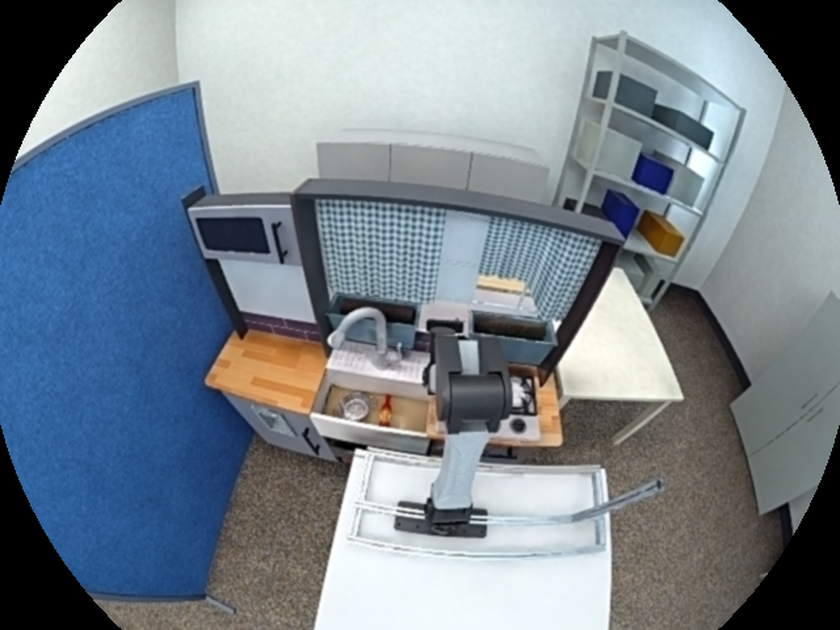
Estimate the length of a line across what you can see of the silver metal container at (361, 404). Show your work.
Actual size ≈ 10.2 cm
Edge pixels: (338, 407), (371, 407)
Size in the image = 371 − 338 = 33 px
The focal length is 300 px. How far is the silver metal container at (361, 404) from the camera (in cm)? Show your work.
Depth = focal length × actual size ÷ size in the image = 300 × 10.2 ÷ 33 = 92.7 cm
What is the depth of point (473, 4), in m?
1.062
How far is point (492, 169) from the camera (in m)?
1.434
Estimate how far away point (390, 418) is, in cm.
83.8
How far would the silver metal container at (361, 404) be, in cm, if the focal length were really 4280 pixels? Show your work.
Depth = focal length × actual size ÷ size in the image = 4280 × 10.2 ÷ 33 = 1322.9 cm
